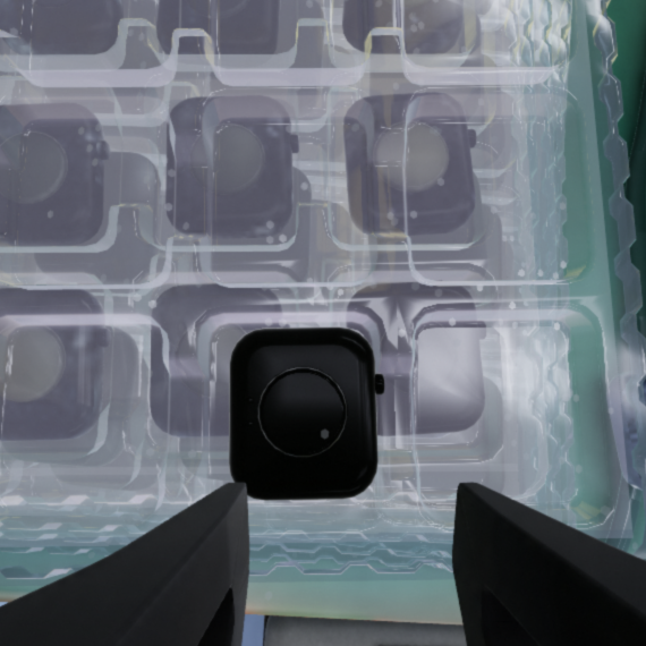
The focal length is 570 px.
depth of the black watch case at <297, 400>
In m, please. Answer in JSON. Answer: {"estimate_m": 0.147}
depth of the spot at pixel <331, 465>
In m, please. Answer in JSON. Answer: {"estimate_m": 0.146}
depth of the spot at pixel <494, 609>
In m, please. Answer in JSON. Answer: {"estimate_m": 0.070}
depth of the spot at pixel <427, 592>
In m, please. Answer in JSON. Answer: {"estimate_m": 0.226}
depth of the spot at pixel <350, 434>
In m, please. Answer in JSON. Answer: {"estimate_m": 0.147}
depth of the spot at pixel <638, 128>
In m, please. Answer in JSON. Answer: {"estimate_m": 0.250}
